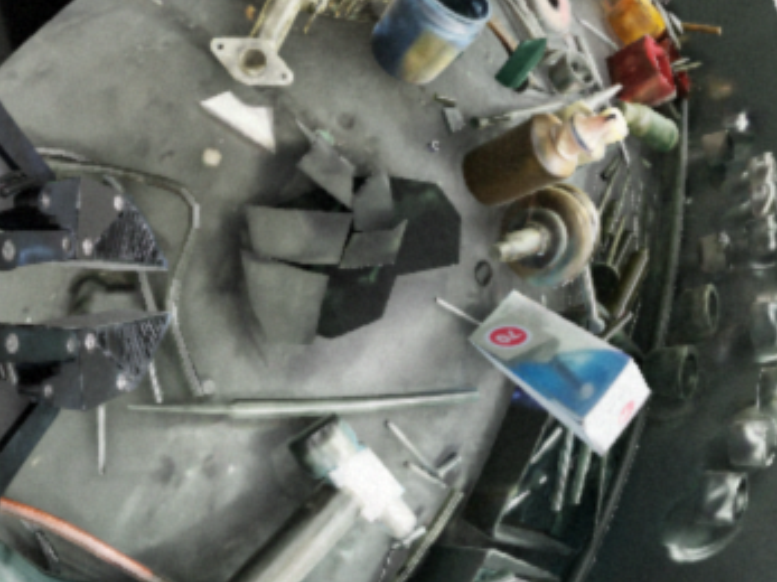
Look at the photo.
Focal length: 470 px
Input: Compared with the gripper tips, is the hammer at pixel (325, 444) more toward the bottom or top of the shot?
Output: bottom
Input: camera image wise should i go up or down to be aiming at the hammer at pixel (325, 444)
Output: down
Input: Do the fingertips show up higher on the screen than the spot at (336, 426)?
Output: yes
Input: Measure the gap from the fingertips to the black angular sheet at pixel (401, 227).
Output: around 0.18 meters
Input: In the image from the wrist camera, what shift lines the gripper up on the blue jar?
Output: right 0.15 meters / up 0.19 meters
